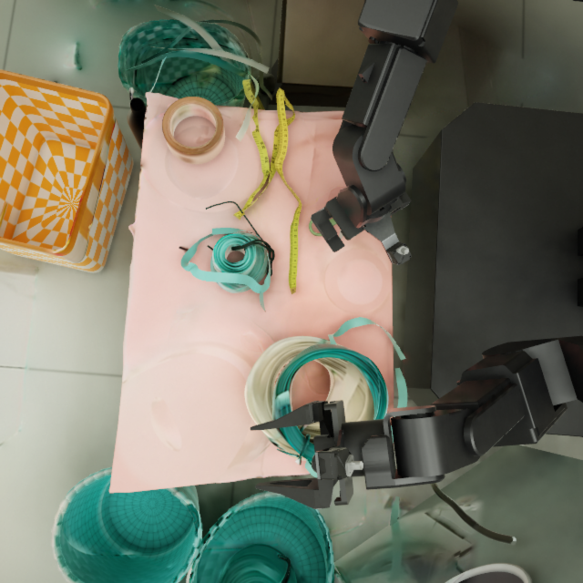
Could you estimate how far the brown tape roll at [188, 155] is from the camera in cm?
97.9 centimeters
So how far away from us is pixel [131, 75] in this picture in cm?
122.9 centimeters
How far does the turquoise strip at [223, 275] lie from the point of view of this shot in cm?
92.0 centimeters
